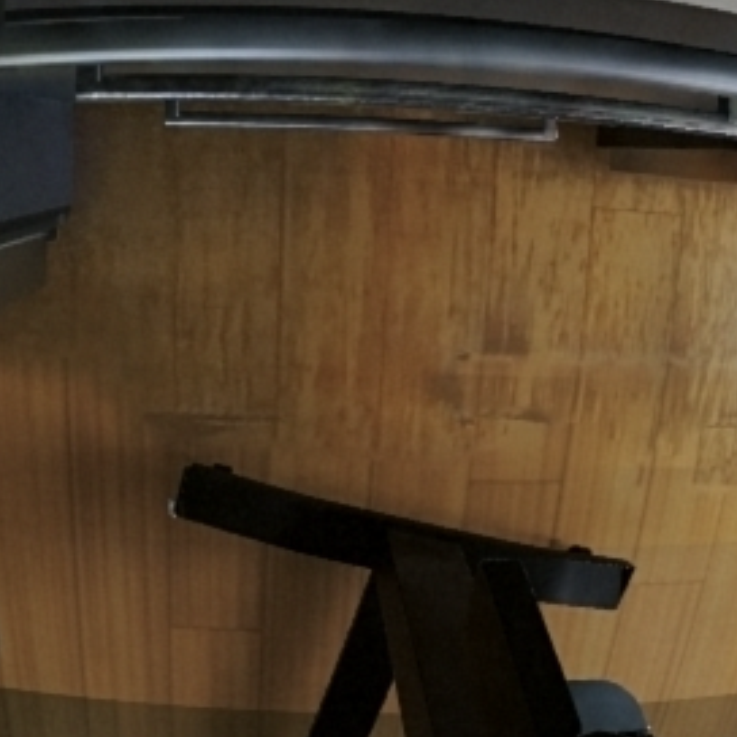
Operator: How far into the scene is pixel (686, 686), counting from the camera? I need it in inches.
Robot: 51 in.
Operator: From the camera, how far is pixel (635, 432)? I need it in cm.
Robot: 116 cm.
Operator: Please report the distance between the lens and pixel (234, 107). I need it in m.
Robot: 1.00 m.
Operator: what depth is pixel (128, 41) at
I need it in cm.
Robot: 21 cm.
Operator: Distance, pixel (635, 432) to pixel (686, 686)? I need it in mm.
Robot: 498 mm.
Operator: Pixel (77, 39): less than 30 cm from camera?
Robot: Yes.
